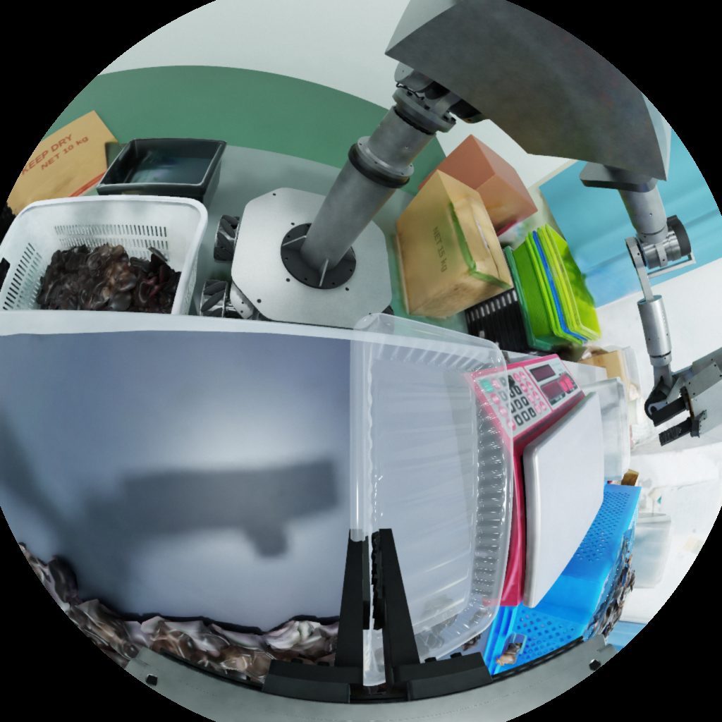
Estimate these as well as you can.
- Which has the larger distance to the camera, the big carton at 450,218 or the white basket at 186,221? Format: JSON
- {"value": "big carton"}
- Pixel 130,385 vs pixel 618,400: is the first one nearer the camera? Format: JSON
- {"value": true}
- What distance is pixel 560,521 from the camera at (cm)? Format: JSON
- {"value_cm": 21}
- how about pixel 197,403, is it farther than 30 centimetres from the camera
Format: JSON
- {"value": false}
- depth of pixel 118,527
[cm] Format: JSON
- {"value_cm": 12}
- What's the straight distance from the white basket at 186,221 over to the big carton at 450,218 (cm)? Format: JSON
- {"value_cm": 101}
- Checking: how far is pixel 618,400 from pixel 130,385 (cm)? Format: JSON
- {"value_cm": 81}
